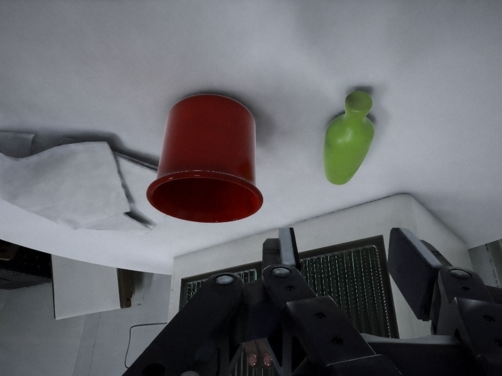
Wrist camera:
The left/right gap between the gripper fingers and the red container at (214, 144) measures 6.8 cm to the left.
The arm's lateral step to align the jaws with the spot at (172, 67) is 10.0 cm to the left.
Counting only the direction the gripper points, the red container at (214, 144) is ahead of the jaw tips by 11.5 cm.
Relative to the gripper, the spot at (396, 177) is on the right.
Moving straight along its axis, the tool tip reaches the level of the spot at (312, 144) after 20.9 cm.
